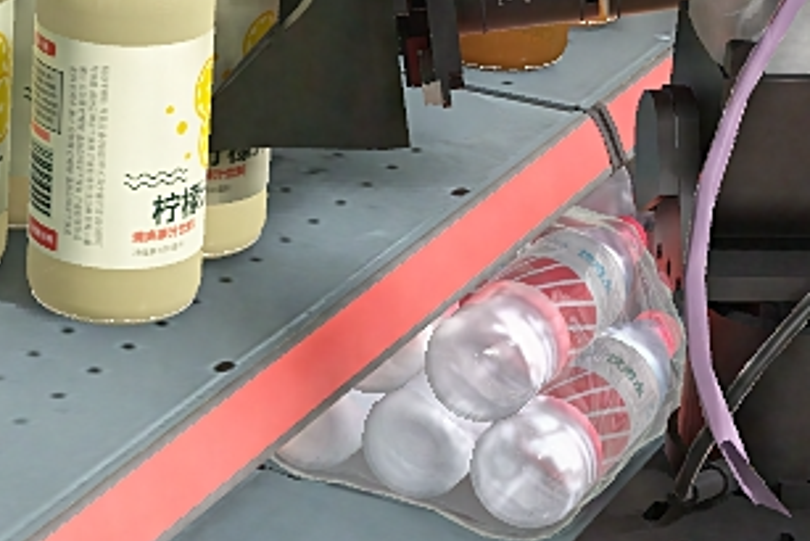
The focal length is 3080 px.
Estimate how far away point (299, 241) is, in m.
1.205
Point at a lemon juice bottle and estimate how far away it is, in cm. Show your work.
Location: (98, 56)
Opposite edges: (34, 63), (211, 71)
Apparent size = sqrt((211 - 34)^2 + (71 - 63)^2) = 177 px
True size: about 6.3 cm
Distance = focal length * true size / apparent size = 3080 * 6.3 / 177 = 109.6 cm
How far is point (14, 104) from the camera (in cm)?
118.0
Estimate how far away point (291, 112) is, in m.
1.135
